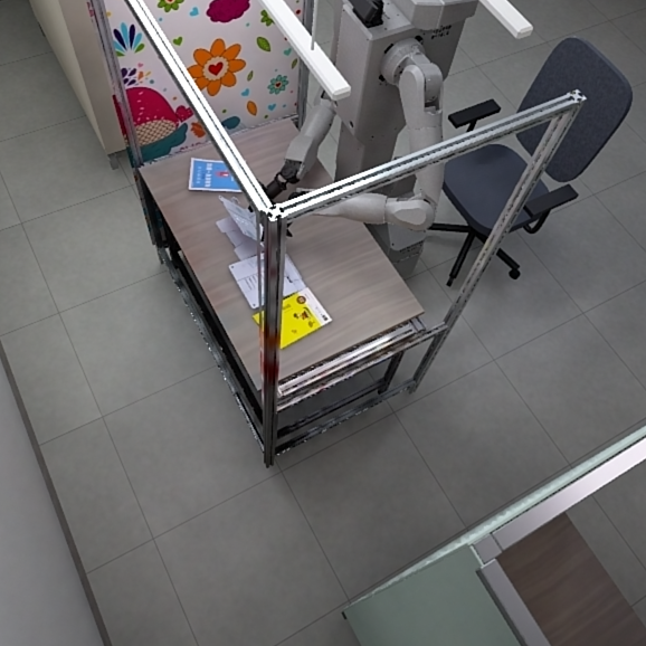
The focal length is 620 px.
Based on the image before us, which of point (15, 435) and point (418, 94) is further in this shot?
point (15, 435)

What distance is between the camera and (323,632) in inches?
97.49

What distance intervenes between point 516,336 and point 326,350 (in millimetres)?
1374

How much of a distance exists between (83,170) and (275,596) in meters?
2.45

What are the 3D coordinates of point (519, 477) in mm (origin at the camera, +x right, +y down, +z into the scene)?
(898, 709, 2841)

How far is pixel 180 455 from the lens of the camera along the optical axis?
2758mm

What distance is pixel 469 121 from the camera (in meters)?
2.92

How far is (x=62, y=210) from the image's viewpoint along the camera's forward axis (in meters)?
3.32

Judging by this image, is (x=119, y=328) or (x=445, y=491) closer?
(x=445, y=491)

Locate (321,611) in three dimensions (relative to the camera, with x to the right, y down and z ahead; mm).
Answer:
(-7, 1169, 2510)

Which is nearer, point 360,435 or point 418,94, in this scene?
point 418,94

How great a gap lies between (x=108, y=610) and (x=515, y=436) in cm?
191.9

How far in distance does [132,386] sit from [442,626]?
2020 millimetres

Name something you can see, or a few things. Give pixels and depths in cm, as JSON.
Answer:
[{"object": "white folding reading stand", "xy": [245, 220], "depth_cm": 238.4}]

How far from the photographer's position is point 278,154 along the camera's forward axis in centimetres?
264.1

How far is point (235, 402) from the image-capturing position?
2.89m

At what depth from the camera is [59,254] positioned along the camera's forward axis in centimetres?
318.9

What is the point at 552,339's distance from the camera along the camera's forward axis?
10.500ft
